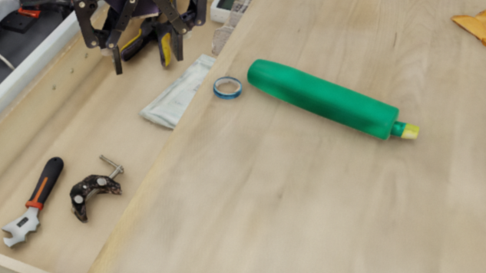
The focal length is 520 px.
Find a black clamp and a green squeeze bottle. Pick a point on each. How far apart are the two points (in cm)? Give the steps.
Black clamp: at (84, 186), depth ≈ 72.8 cm
Green squeeze bottle: at (279, 83), depth ≈ 64.8 cm
Difference in the image plane ≈ 29.8 cm
Depth difference = 72.8 − 64.8 = 8.0 cm
Distance = √(difference in the image plane² + depth difference²) = √(29.8² + 8.0²) = 30.9 cm
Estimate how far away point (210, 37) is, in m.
1.005
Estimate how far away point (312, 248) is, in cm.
51.8
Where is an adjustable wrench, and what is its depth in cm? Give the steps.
Pixel: (24, 222)
Edges: (7, 246), (63, 166)
Size in pixels = √((63 − 7)² + (246 − 166)²) = 98 px
Physical size ≈ 14.1 cm
Depth = focal length × physical size / size in pixels = 520 × 14.1 / 98 = 74.8 cm
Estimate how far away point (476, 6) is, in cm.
81.5
